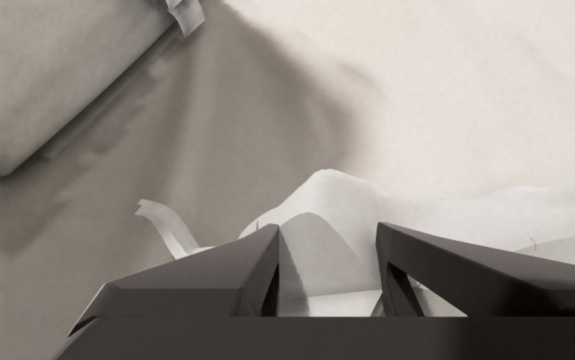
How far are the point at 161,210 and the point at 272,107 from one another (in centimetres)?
12.8

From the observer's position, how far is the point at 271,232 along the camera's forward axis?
9.6 cm

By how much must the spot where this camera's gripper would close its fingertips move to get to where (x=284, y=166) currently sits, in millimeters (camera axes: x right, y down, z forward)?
(-14, -28, 115)

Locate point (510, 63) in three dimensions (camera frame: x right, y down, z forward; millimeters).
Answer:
(162, -84, 283)

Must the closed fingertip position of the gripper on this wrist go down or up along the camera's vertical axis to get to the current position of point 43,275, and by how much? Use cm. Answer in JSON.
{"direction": "down", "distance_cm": 3.1}

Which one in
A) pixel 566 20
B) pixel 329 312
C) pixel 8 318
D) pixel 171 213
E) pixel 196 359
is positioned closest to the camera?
pixel 196 359

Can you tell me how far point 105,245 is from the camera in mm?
215

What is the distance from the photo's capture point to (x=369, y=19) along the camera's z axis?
0.31 metres

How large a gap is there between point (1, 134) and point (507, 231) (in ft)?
0.81

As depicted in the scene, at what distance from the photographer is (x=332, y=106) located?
0.863ft

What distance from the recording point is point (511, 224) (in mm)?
126

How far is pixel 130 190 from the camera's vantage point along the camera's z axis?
232 millimetres

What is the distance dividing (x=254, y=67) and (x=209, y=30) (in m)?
0.05

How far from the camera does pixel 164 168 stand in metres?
0.24

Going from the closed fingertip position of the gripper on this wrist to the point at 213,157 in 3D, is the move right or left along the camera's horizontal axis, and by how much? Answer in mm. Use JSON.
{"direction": "left", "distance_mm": 59}

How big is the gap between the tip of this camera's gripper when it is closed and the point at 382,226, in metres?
0.02

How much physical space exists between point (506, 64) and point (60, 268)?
317mm

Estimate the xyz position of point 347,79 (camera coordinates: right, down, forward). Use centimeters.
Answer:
(4.2, -7.0, 27.5)

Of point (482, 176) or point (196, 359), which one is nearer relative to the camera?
point (196, 359)

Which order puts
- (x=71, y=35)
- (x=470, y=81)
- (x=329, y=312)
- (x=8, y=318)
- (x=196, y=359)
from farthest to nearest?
1. (x=470, y=81)
2. (x=71, y=35)
3. (x=8, y=318)
4. (x=329, y=312)
5. (x=196, y=359)

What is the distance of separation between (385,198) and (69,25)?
200mm

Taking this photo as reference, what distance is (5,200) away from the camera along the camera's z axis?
22.8cm

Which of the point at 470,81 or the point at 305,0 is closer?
the point at 470,81

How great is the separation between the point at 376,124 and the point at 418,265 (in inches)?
7.08

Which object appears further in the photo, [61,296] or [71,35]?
[71,35]

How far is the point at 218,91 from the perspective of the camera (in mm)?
270

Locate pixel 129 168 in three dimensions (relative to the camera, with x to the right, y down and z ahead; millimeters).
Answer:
(-96, -7, 239)
